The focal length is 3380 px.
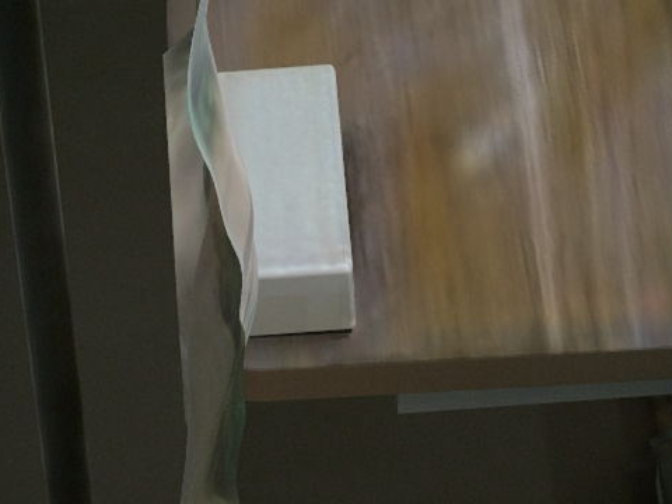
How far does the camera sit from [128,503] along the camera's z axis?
265.6 cm

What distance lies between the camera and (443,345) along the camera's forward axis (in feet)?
5.287

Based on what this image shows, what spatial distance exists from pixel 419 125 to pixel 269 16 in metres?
0.112

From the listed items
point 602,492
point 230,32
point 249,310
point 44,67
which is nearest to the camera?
point 249,310

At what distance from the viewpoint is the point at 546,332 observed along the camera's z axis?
161.6 cm

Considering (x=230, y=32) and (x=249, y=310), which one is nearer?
(x=249, y=310)

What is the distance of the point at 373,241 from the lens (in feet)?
5.439

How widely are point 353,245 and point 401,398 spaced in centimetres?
7.9

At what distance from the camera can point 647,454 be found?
2.683m

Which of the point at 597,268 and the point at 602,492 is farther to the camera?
the point at 602,492

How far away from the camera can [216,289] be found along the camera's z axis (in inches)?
59.16

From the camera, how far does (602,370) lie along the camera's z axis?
5.311ft

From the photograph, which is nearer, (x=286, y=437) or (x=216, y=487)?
(x=216, y=487)

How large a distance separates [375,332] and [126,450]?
109.7 centimetres

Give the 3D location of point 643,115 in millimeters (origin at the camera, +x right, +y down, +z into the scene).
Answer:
(156, -69, 1715)

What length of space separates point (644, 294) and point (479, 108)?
0.149 m

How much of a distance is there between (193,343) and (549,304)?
19.2cm

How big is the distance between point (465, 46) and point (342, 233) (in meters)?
0.193

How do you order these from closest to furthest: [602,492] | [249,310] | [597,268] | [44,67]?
[249,310], [44,67], [597,268], [602,492]

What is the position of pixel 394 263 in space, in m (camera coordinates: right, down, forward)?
(0.028, 0.006, 1.648)

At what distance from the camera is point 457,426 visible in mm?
2705

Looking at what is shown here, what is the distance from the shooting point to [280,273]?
62.27 inches

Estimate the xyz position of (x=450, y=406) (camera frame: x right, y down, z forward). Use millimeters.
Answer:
(56, 75, 1647)
